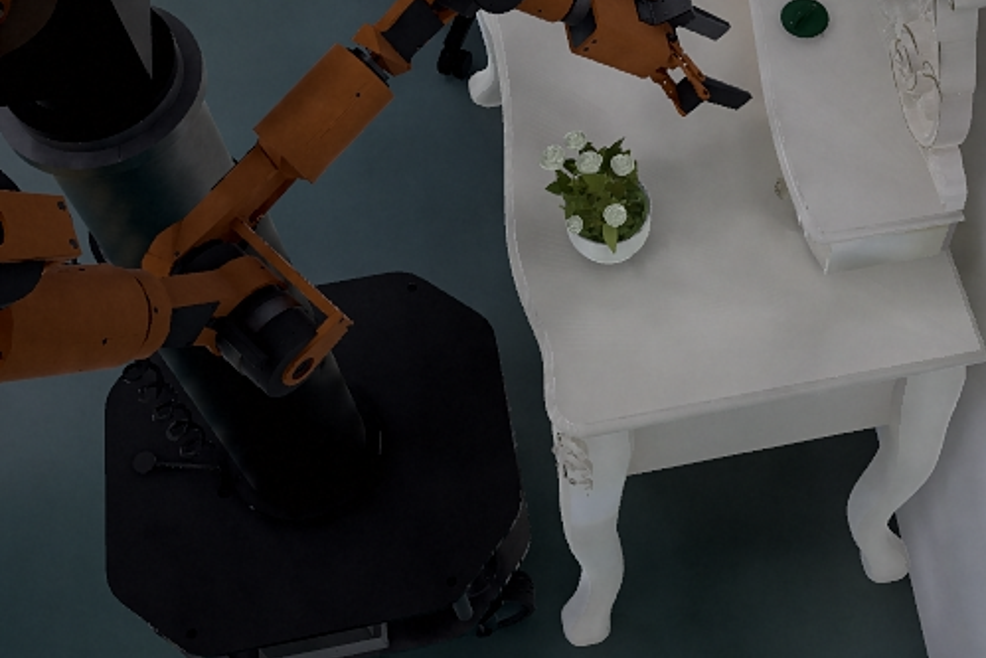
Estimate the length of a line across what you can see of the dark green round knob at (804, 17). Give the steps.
Physical size ≈ 5.4 cm
Endpoints: (780, 17), (829, 17)
Apparent size = 829 - 780 = 49 px
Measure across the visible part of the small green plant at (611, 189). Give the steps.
Physical size ≈ 8.1 cm
Endpoints: (565, 209), (637, 179)
Apparent size = √((637 - 565)² + (209 - 179)²) = 78 px
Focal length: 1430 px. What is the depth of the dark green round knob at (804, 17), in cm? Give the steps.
Depth = focal length · physical size / apparent size = 1430 · 5.4 / 49 = 157.6 cm
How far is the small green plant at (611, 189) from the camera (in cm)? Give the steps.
Depth = focal length · physical size / apparent size = 1430 · 8.1 / 78 = 148.5 cm
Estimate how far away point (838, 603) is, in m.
2.104
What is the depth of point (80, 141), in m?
1.091
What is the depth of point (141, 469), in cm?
180.3
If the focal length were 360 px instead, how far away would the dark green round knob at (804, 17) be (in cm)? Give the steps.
Depth = focal length · physical size / apparent size = 360 · 5.4 / 49 = 39.7 cm
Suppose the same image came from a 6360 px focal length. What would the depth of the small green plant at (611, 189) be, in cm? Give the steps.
Depth = focal length · physical size / apparent size = 6360 · 8.1 / 78 = 660.5 cm
